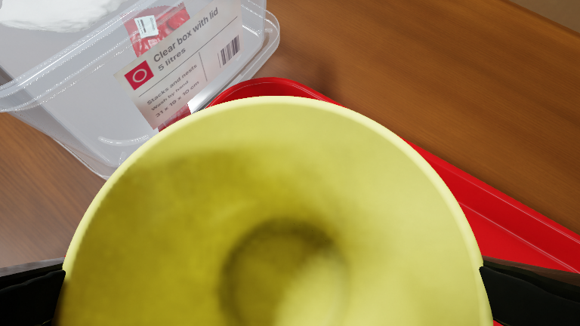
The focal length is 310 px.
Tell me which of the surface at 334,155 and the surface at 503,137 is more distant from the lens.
the surface at 503,137
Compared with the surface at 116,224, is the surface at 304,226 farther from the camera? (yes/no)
yes
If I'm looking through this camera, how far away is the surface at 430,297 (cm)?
6.8 centimeters
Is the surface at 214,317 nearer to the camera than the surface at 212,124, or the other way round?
the surface at 212,124
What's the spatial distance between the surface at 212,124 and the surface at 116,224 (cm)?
2.9 centimeters
